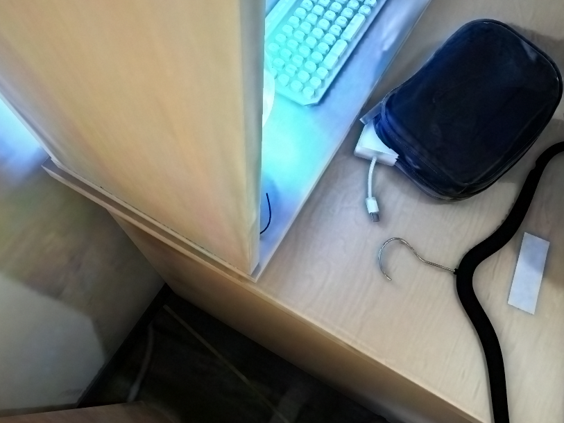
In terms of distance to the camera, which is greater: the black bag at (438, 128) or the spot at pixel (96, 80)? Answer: the black bag at (438, 128)
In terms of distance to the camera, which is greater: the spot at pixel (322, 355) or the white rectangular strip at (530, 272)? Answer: the spot at pixel (322, 355)
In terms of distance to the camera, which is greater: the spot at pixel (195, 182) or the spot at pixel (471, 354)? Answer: the spot at pixel (471, 354)
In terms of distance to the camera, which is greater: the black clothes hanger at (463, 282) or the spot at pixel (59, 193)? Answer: the spot at pixel (59, 193)
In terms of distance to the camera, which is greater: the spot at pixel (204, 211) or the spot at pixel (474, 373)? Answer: the spot at pixel (474, 373)
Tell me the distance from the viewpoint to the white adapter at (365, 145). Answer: 20.3 inches
